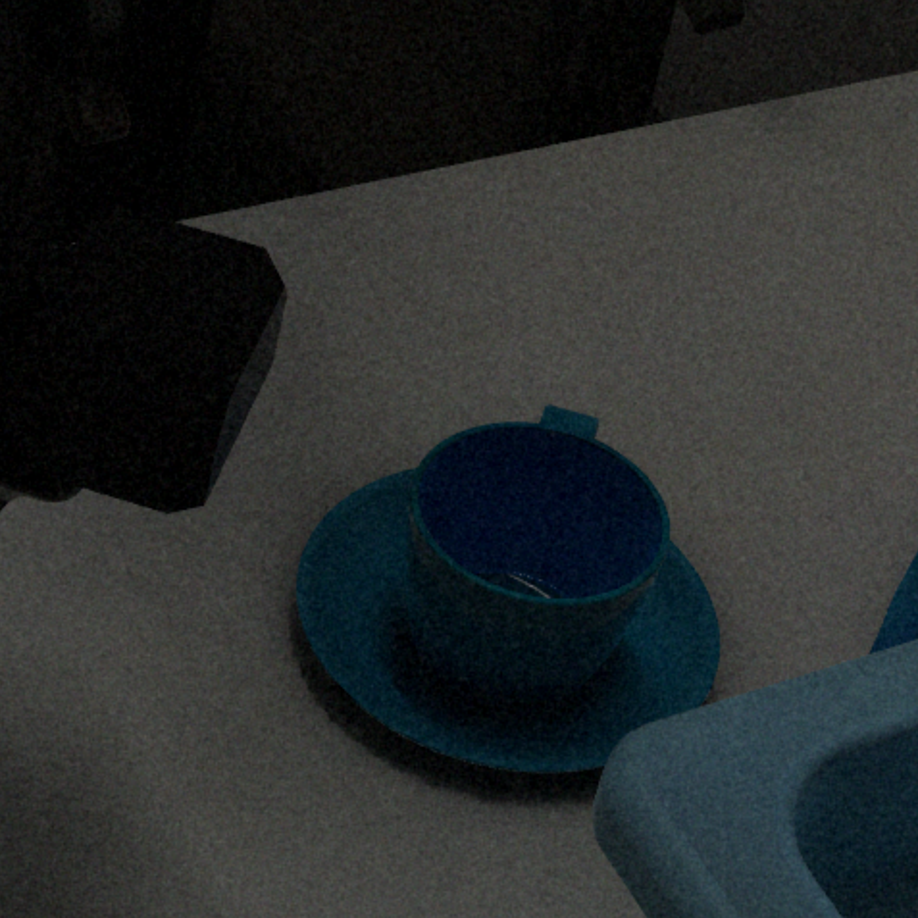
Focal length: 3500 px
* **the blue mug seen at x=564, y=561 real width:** 5.7 cm
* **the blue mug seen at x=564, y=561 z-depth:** 81.3 cm
